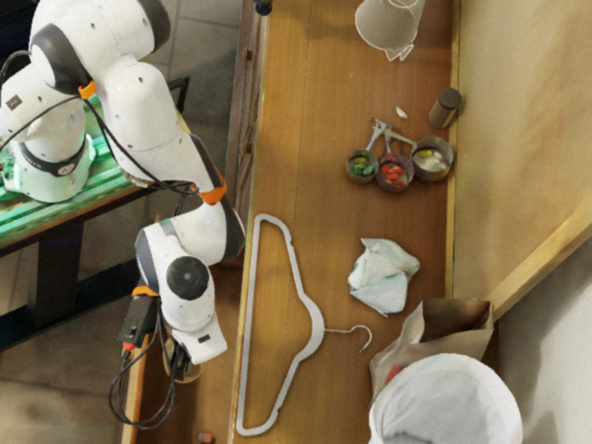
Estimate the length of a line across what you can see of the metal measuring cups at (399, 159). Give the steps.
Physical span ≈ 17.4 cm
Edge pixels: (362, 148), (446, 173)
Span in pixels = √((446 - 362)² + (173 - 148)²) = 88 px
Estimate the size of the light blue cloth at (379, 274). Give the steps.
Physical span ≈ 11.0 cm
Edge pixels: (354, 264), (406, 286)
Span in pixels = √((406 - 354)² + (286 - 264)²) = 56 px
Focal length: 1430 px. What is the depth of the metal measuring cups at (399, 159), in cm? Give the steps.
Depth = focal length · physical span / span in pixels = 1430 · 17.4 / 88 = 282.7 cm
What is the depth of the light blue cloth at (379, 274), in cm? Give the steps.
Depth = focal length · physical span / span in pixels = 1430 · 11.0 / 56 = 280.9 cm
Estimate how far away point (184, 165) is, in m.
2.219
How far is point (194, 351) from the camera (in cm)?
237.7
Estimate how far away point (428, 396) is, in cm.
245.0
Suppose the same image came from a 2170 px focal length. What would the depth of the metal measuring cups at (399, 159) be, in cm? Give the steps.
Depth = focal length · physical span / span in pixels = 2170 · 17.4 / 88 = 429.1 cm
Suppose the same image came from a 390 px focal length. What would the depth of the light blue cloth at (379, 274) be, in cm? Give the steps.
Depth = focal length · physical span / span in pixels = 390 · 11.0 / 56 = 76.6 cm
